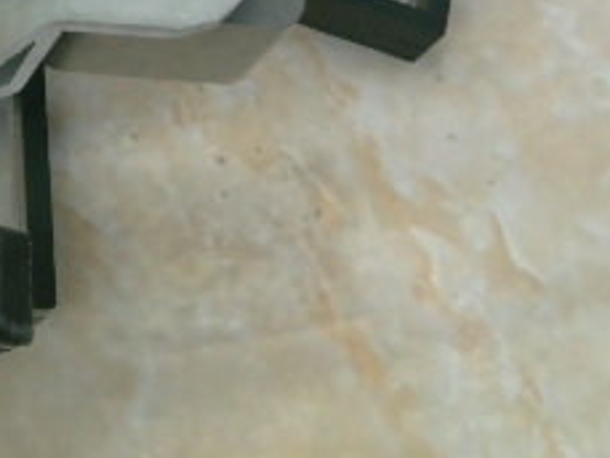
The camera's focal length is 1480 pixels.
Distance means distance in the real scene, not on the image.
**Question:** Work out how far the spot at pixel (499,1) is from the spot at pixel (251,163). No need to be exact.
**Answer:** 11 cm

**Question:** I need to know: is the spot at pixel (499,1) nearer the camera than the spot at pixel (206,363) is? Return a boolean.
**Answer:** false

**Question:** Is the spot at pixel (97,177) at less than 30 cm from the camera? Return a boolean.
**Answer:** false

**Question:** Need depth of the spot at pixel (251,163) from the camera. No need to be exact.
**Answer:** 43 cm

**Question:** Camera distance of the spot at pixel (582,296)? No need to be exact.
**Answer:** 46 cm

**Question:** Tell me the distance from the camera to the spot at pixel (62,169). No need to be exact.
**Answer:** 41 cm

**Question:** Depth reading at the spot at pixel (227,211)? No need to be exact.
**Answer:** 43 cm

